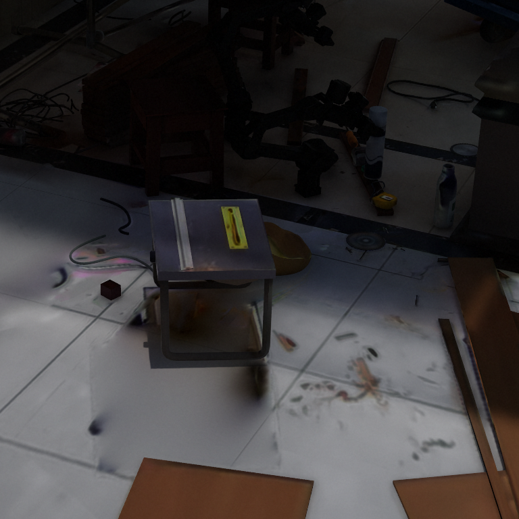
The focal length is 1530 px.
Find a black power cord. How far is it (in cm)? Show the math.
Location: (433, 105)
Edges: (387, 88), (464, 102)
Apparent span = sqrt((464 - 387)^2 + (102 - 88)^2) = 78 px
Real span: about 29.0 cm
Depth = focal length * real span / apparent span = 1530 * 29.0 / 78 = 568.8 cm
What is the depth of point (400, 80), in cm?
570.5
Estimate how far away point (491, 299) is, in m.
4.254
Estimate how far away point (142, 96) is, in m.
4.789
